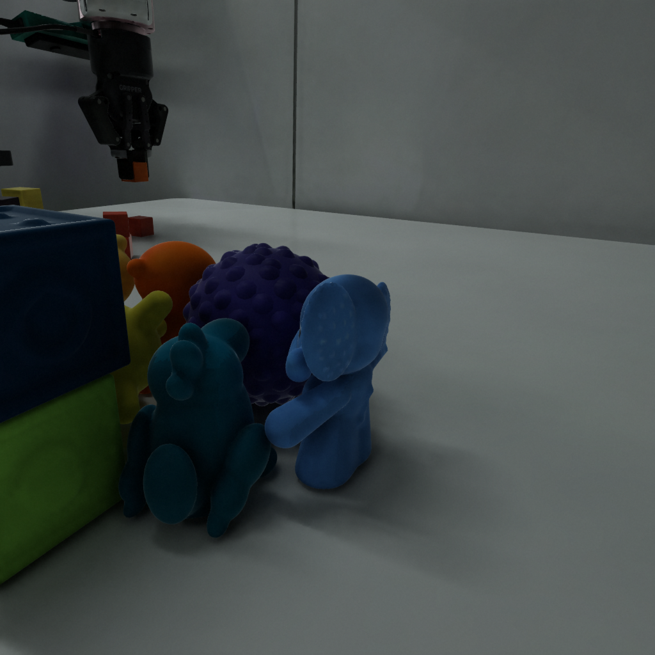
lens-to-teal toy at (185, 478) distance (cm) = 16
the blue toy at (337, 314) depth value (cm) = 16
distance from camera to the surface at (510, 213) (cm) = 88
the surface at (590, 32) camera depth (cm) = 75
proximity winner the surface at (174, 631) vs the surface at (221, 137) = surface at (174, 631)
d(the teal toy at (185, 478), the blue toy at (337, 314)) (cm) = 8
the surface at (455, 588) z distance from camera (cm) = 15
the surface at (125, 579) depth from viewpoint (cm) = 15
